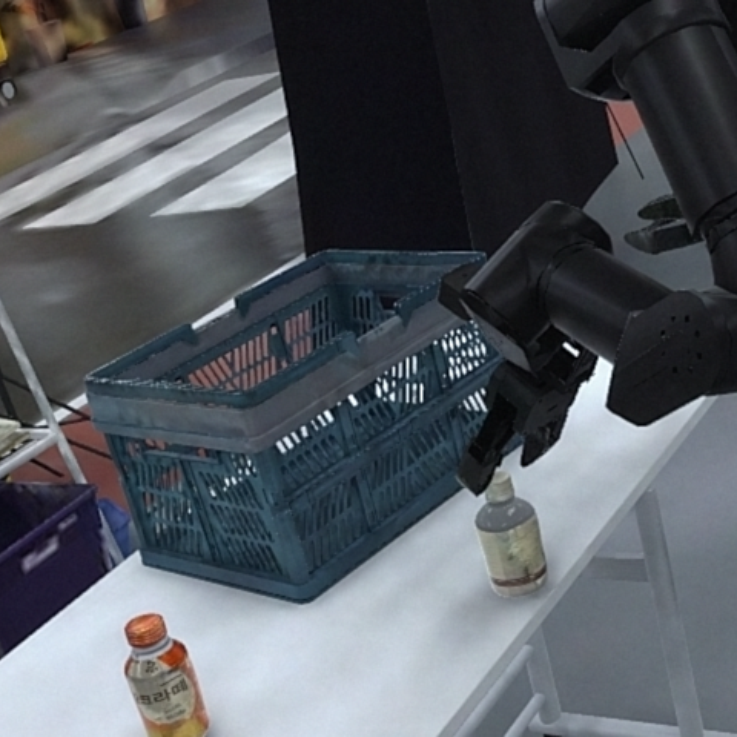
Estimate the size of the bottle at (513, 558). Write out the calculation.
True size ≈ 10.6 cm
Edges: (502, 500), (521, 597)
Apparent size = sqrt((521 - 502)^2 + (597 - 500)^2) = 99 px
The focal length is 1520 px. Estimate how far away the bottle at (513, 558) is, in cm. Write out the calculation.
Depth = focal length * true size / apparent size = 1520 * 10.6 / 99 = 162.7 cm
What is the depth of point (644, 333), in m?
1.10
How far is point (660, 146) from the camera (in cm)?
111.8
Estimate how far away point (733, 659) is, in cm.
272.7
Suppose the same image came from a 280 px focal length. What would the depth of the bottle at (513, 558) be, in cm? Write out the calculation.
Depth = focal length * true size / apparent size = 280 * 10.6 / 99 = 30.0 cm
